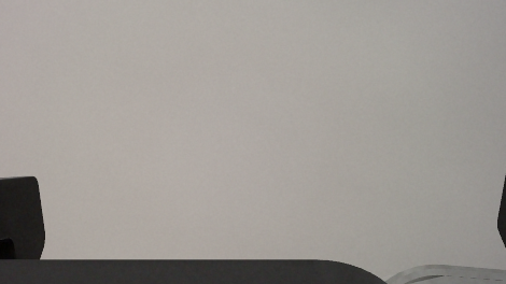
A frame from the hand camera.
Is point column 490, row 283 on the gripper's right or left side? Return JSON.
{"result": "right"}

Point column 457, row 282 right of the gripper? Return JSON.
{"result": true}

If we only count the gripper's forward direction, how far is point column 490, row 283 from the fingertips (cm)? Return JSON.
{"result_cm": 17.0}

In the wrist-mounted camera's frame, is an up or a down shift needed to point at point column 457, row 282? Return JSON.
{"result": "down"}

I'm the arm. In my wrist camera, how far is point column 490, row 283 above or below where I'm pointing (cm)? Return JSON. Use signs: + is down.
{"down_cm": 13.2}

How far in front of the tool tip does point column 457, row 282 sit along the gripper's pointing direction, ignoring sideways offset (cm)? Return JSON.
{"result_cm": 17.0}

